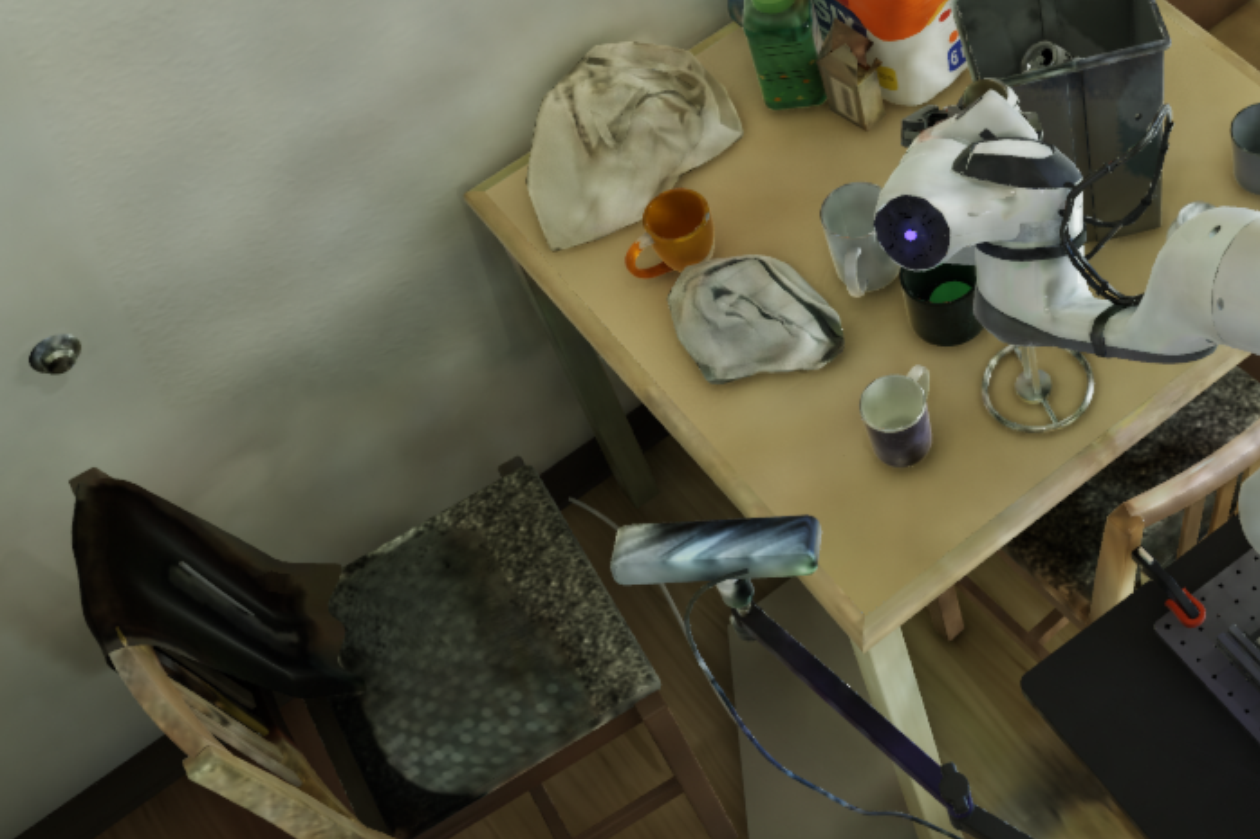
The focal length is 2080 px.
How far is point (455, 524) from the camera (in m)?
2.81
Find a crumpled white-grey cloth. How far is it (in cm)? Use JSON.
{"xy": [793, 325], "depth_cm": 251.2}
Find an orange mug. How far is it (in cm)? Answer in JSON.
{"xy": [690, 233], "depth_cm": 256.9}
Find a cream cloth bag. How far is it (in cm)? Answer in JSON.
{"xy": [609, 168], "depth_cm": 269.3}
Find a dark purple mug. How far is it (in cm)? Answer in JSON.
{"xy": [901, 437], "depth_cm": 236.4}
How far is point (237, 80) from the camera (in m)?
2.46
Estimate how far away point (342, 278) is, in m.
2.76
